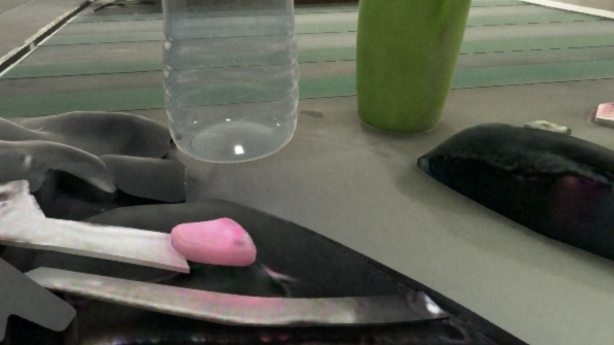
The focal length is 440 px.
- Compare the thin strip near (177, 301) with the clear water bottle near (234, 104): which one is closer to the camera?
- The thin strip.
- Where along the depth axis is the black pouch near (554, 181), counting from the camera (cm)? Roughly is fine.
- 20 cm.
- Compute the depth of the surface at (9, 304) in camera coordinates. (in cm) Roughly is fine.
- 12 cm.
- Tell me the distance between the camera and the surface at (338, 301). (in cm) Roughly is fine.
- 15 cm.
